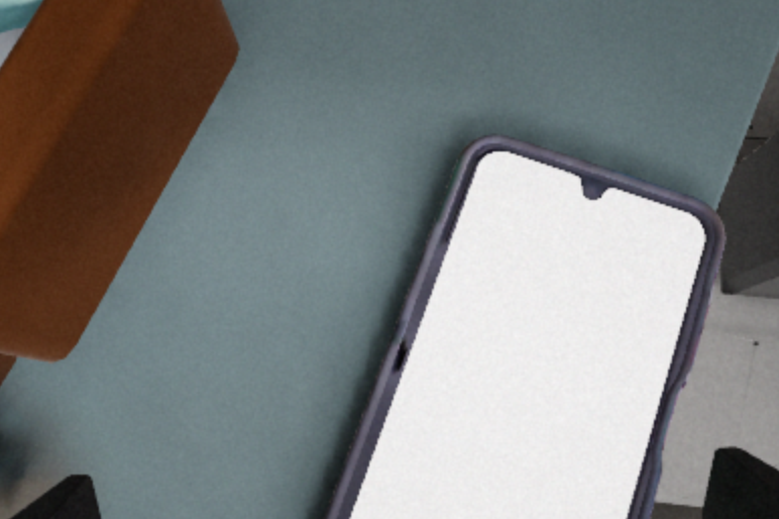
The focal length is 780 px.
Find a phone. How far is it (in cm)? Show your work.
Pixel: (566, 253)
Edge pixels: (365, 406), (655, 499)
Size in pixels = sqrt((655 - 365)**2 + (499 - 406)**2) = 305 px
Real size ~ 7.9 cm
Distance = focal length * real size / size in pixels = 780 * 7.9 / 305 = 20.2 cm
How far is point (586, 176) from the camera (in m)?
0.227
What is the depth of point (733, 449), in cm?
10.3
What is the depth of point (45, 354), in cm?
21.9
